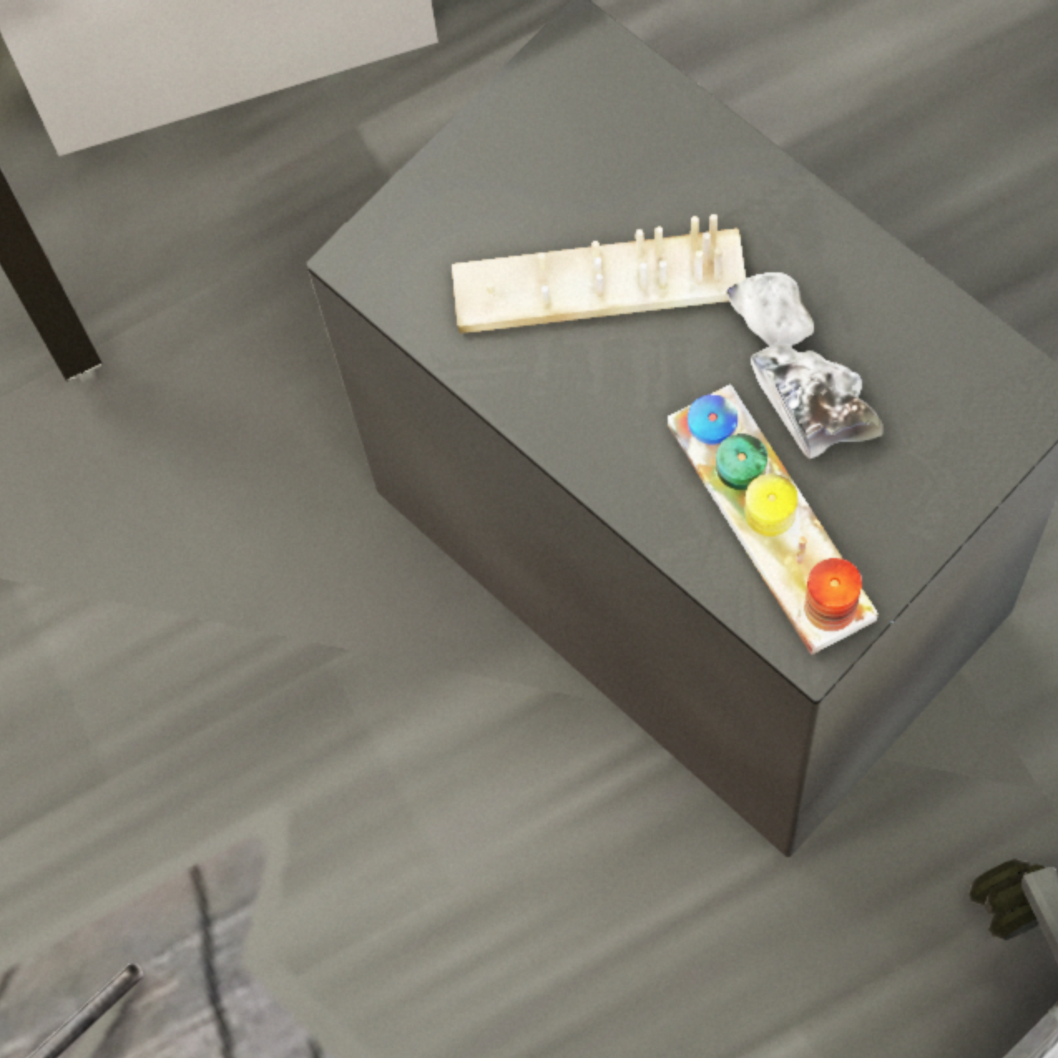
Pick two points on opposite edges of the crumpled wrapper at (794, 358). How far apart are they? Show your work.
Real size ≈ 14.4 cm
Edge pixels: (744, 279), (848, 441)
Size in pixels = √((848 - 744)² + (441 - 279)²) = 193 px
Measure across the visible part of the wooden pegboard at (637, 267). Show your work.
Real size ≈ 21.5 cm
Edge pixels: (455, 290), (742, 254)
Size in pixels = √((742 - 455)² + (290 - 254)²) = 289 px
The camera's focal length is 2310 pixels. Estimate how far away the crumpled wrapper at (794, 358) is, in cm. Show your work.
Depth = focal length × real size / size in pixels = 2310 × 14.4 / 193 = 172.4 cm
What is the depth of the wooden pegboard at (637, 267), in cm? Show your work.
Depth = focal length × real size / size in pixels = 2310 × 21.5 / 289 = 171.9 cm
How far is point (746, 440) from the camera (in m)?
1.649
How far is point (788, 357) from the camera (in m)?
1.675
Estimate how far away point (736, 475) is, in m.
1.641
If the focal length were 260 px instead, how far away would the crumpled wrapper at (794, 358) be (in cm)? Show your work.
Depth = focal length × real size / size in pixels = 260 × 14.4 / 193 = 19.4 cm
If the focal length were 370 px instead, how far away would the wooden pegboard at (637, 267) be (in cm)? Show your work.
Depth = focal length × real size / size in pixels = 370 × 21.5 / 289 = 27.5 cm
